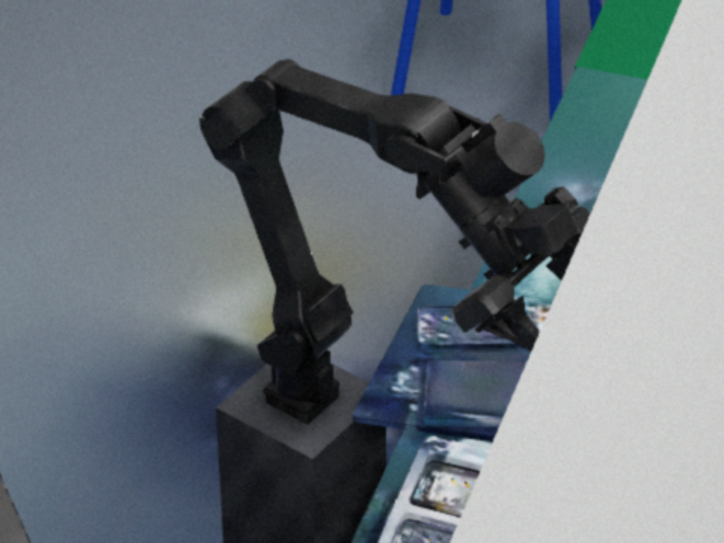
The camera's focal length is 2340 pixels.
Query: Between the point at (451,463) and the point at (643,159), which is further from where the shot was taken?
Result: Of the two, the point at (643,159) and the point at (451,463), the farther is the point at (451,463).
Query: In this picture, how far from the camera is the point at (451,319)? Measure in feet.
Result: By my estimate, the point at (451,319) is 9.1 ft from the camera.
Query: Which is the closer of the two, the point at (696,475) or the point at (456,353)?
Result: In this photo, of the point at (696,475) and the point at (456,353), the one closer to the camera is the point at (696,475).
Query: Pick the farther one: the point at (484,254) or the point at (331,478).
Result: Looking at the point at (484,254) and the point at (331,478), the one further back is the point at (331,478).
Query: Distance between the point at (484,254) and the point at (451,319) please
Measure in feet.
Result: The distance separating the point at (484,254) and the point at (451,319) is roughly 1.5 ft.
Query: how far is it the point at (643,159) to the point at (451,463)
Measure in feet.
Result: Taking depth into account, the point at (643,159) and the point at (451,463) are 5.1 ft apart.
